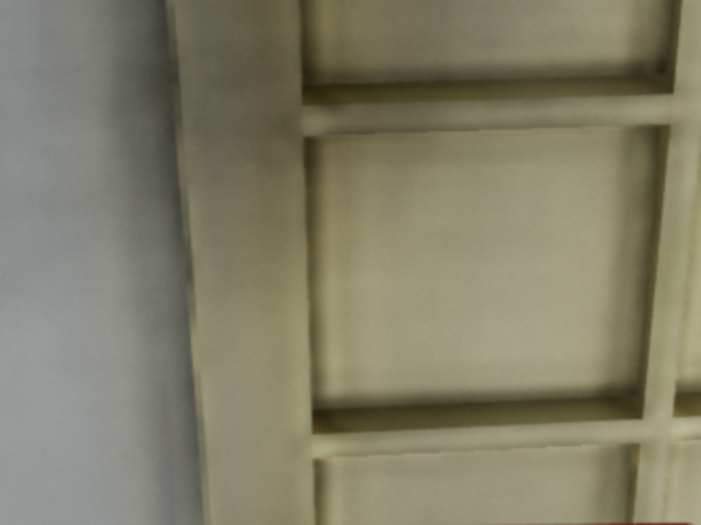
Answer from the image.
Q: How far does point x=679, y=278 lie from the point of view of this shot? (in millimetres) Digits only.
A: 139
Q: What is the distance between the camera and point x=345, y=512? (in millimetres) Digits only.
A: 155
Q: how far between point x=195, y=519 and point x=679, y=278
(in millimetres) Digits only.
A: 49
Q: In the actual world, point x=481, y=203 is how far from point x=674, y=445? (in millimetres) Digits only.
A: 30
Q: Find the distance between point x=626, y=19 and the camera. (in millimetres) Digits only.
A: 131
